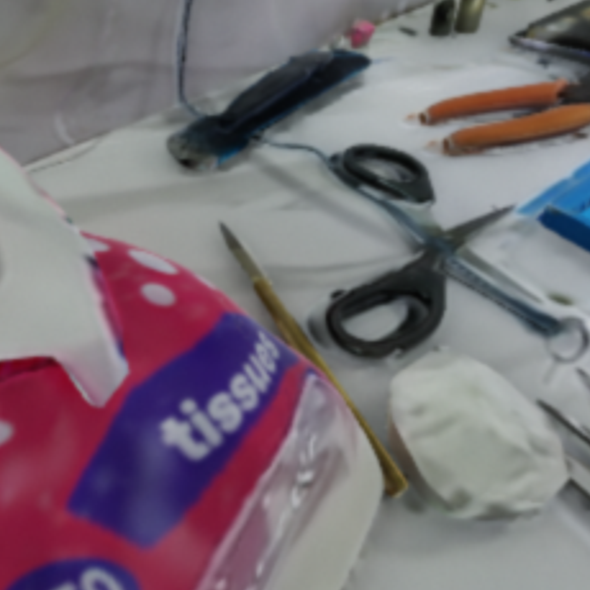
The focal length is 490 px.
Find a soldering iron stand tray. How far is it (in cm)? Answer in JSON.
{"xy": [583, 24], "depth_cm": 33.0}
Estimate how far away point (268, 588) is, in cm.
9.5
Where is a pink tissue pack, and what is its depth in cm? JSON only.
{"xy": [150, 480], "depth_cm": 8.4}
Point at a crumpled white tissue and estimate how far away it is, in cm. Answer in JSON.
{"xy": [437, 419], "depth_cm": 14.5}
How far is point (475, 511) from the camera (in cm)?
13.9
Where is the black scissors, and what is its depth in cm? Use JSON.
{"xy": [406, 280], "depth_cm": 20.0}
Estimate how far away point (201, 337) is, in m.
0.097
